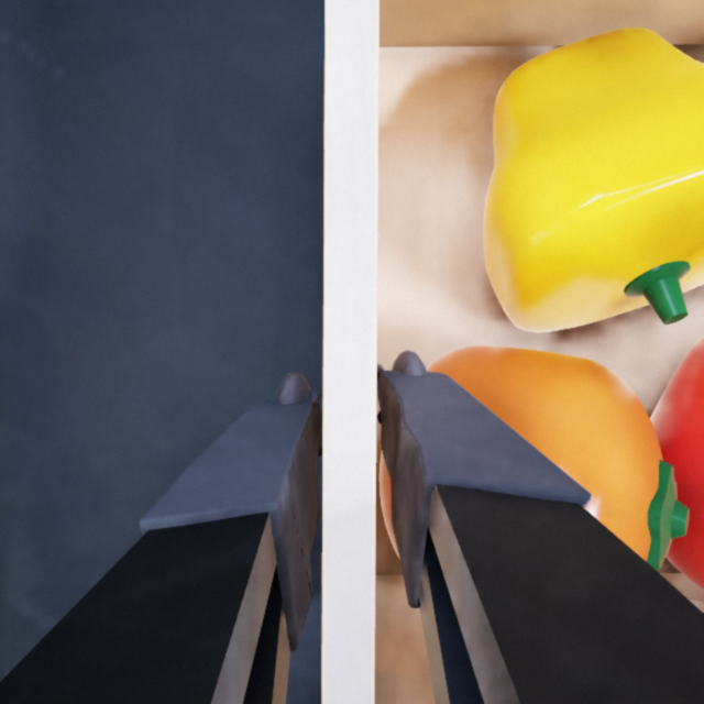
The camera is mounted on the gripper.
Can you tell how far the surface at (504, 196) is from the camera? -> ~12.4 centimetres
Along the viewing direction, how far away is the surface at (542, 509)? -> ~7.5 centimetres
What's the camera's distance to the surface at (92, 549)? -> ~18.3 centimetres
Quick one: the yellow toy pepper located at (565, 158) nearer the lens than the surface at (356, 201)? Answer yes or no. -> no
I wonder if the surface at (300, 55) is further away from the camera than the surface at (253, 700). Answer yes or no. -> yes
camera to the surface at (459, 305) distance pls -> ~16.3 centimetres
